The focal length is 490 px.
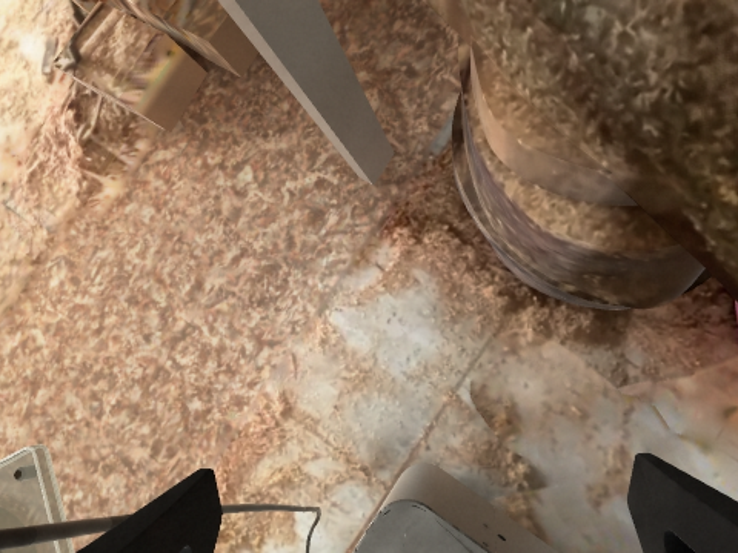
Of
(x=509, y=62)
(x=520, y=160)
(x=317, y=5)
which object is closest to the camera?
(x=509, y=62)

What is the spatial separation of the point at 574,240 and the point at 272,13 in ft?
1.171

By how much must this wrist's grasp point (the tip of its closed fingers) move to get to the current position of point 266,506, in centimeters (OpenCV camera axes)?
(-10.6, 17.1, 37.0)

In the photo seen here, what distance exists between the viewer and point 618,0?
29.5 cm

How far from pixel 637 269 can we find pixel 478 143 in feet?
0.666

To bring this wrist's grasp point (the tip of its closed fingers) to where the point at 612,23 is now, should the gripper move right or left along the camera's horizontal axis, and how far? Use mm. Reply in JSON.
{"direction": "right", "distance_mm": 145}

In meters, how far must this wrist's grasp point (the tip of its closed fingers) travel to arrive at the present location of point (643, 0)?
0.319

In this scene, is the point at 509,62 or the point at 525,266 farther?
the point at 525,266

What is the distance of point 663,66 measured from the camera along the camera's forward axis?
29.1 centimetres

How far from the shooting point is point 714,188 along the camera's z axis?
30.2 centimetres

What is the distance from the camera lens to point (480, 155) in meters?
0.470

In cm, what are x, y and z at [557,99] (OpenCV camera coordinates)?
(14.4, -13.5, 36.3)

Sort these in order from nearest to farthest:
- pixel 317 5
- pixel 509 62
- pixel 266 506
pixel 509 62
pixel 266 506
pixel 317 5

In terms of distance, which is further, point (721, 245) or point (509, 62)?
point (509, 62)

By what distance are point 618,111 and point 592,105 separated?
0.81 inches

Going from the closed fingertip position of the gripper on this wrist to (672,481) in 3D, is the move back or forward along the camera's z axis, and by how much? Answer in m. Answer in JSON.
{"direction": "back", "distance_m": 0.022}

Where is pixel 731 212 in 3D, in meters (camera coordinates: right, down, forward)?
(0.234, -0.041, 0.299)

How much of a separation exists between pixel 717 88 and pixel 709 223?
8.9 cm

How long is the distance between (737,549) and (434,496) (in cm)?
66.9

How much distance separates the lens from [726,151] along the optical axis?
28.6 cm

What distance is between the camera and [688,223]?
1.096 feet

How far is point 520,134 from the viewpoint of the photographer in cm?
38.7

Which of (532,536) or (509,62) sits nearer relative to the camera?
(509,62)

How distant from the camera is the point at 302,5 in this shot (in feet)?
1.670

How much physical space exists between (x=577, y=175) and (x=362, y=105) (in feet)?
1.380

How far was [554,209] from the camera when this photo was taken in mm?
442

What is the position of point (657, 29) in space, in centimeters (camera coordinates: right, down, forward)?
(17.6, -15.1, 28.7)
